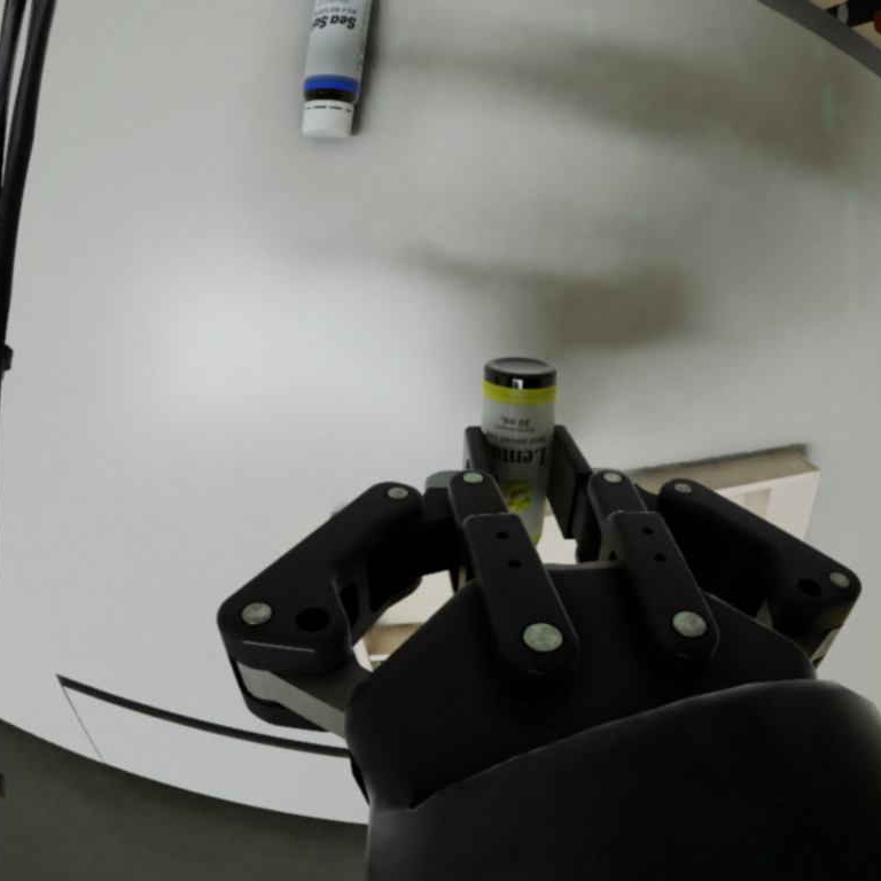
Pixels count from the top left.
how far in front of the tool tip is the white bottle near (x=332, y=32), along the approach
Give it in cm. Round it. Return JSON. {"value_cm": 5}
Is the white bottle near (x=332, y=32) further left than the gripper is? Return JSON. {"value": true}
